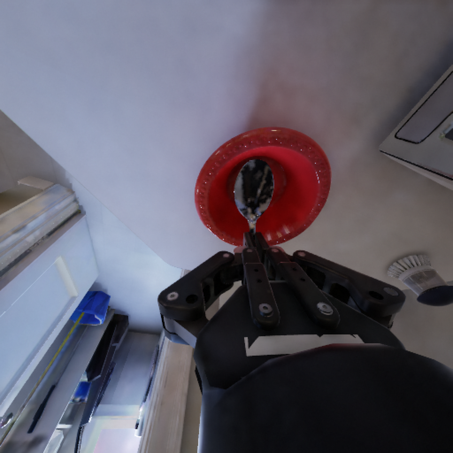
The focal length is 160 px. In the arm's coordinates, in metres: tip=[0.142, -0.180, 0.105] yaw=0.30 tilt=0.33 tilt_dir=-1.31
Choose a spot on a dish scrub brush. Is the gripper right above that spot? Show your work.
Dish scrub brush: pixel (421, 268)
Where the gripper would land: (243, 199)
Offset right in the picture ≈ 0.337 m
Offset up in the picture ≈ -0.132 m
Picture right, in the arm's axes = (cos(yaw), sin(yaw)) = (cos(0.30), sin(0.30)) = (0.955, 0.296)
Picture up, in the arm's axes = (-sin(yaw), cos(yaw)) = (-0.296, 0.955)
Move = offset right * picture right + offset up * picture up = 0.337 * (0.955, 0.296) + (-0.132) * (-0.296, 0.955) = (0.361, -0.026) m
Goal = tip + move = (0.142, -0.180) + (0.361, -0.026) = (0.503, -0.206) m
Distance to move = sqrt(0.361^2 + (-0.026)^2) = 0.362 m
Lined up (within 0.02 m)? 0.362 >= 0.02, so no
